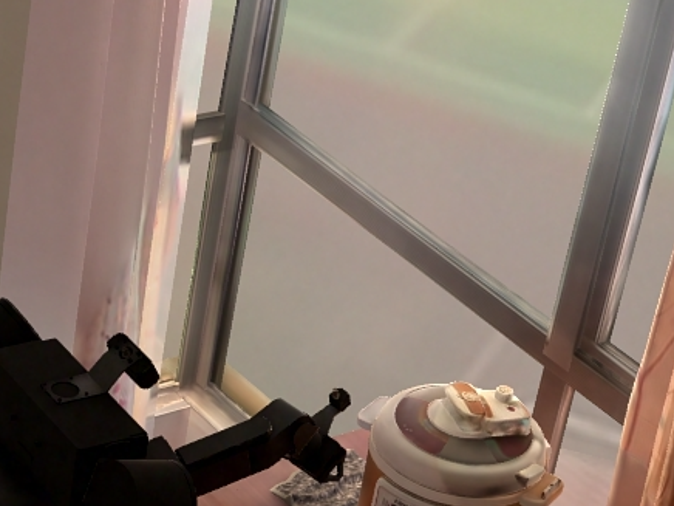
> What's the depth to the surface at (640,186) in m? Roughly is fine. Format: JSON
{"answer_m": 4.5}
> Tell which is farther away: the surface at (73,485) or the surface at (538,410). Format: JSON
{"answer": "surface at (538,410)"}
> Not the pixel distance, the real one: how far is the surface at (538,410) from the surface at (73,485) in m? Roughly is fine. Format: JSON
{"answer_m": 1.2}
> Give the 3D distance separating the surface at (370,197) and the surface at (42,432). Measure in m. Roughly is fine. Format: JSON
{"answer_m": 1.3}
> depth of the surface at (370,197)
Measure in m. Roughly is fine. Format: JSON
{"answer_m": 5.0}
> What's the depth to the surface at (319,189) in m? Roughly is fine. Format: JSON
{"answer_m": 5.1}
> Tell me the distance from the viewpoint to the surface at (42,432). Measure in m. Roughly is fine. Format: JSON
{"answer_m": 3.9}
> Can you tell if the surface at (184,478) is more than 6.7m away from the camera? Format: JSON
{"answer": false}
